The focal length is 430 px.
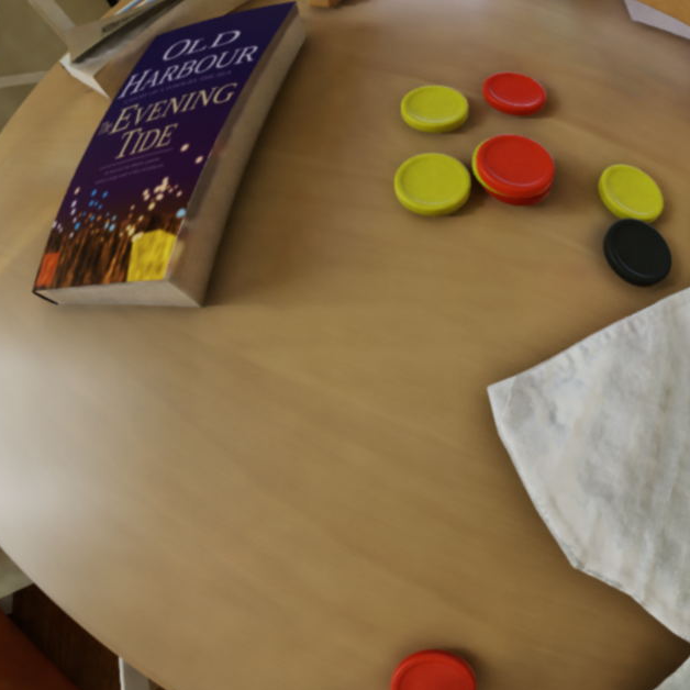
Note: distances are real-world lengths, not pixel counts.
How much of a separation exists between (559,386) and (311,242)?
11.2 cm

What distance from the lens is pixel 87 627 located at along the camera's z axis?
150 millimetres

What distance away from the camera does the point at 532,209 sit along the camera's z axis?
0.164 m

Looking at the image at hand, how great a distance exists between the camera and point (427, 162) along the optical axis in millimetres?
173

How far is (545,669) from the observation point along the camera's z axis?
4.37 inches

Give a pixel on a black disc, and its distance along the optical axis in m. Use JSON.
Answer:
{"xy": [630, 243], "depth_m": 0.146}

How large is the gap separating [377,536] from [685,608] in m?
0.117

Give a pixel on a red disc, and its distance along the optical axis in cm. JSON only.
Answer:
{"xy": [419, 687], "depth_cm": 11.5}

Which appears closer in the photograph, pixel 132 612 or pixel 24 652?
pixel 132 612

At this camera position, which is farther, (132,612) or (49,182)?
(49,182)

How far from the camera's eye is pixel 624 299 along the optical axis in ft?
0.477

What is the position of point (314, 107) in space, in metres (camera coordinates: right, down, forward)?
(-0.020, -0.124, 0.202)

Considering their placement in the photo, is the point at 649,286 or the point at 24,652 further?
the point at 24,652

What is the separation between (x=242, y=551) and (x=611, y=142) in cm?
24.8

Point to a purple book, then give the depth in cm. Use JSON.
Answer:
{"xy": [111, 227], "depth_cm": 16.8}

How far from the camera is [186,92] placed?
18.7 cm

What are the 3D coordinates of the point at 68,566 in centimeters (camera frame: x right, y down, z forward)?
(-14.1, 9.6, 16.0)

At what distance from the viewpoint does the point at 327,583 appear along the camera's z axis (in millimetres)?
137

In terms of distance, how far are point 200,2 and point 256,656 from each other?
391 millimetres

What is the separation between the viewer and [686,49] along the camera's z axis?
18.6 centimetres
